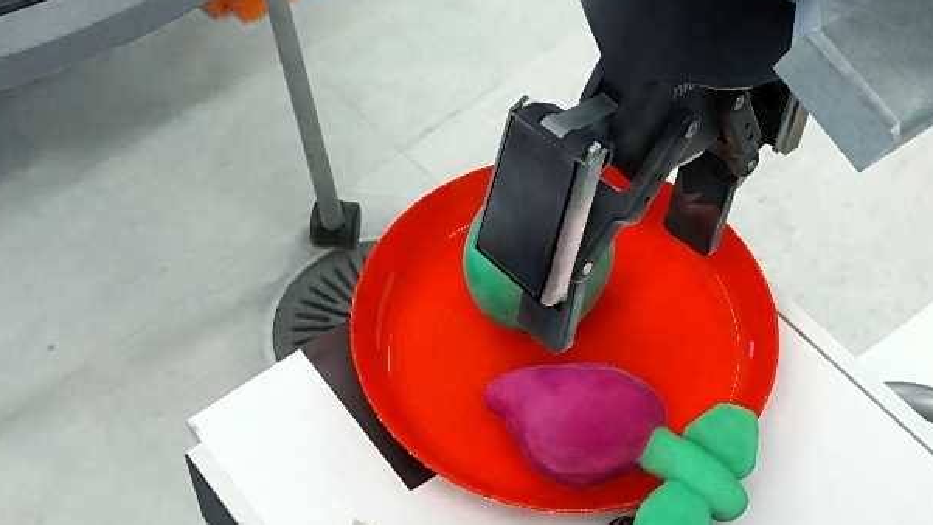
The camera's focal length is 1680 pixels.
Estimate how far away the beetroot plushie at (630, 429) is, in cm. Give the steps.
Actual size ≈ 9.1 cm
Opposite edges: (557, 365), (735, 520)
Size in pixels = √((735 − 557)² + (520 − 365)²) = 236 px
Distance = focal length × actual size ÷ size in pixels = 1680 × 9.1 ÷ 236 = 64.8 cm
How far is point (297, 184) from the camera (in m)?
1.877
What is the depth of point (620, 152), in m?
0.541
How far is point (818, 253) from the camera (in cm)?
176.7
